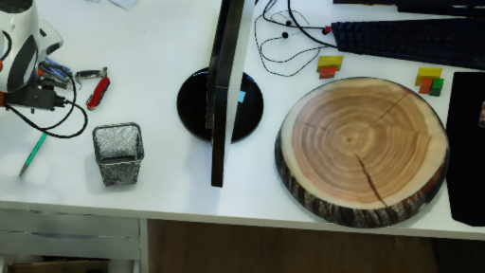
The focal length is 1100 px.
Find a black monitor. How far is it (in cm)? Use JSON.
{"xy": [230, 93], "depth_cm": 200.1}
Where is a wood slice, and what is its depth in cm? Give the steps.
Pixel: (329, 138)
Endpoints: (273, 152), (448, 152)
Size in pixels = 448 - 273 = 175 px
Actual size: about 37.0 cm
Distance from the camera = focal length * actual size / size in pixels = 1100 * 37.0 / 175 = 232.6 cm
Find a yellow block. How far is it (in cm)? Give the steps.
Pixel: (330, 59)
Endpoints: (317, 64), (340, 64)
Size in pixels = 340 - 317 = 23 px
Actual size: about 5.4 cm
Distance from the camera = focal length * actual size / size in pixels = 1100 * 5.4 / 23 = 258.3 cm
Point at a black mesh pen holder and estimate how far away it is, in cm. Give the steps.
Pixel: (115, 175)
Endpoints: (115, 124), (123, 185)
Size in pixels = sqrt((123 - 115)^2 + (185 - 124)^2) = 62 px
Actual size: about 13.3 cm
Distance from the camera = focal length * actual size / size in pixels = 1100 * 13.3 / 62 = 236.0 cm
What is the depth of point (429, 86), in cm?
246.0
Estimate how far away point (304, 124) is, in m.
2.333
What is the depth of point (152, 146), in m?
2.357
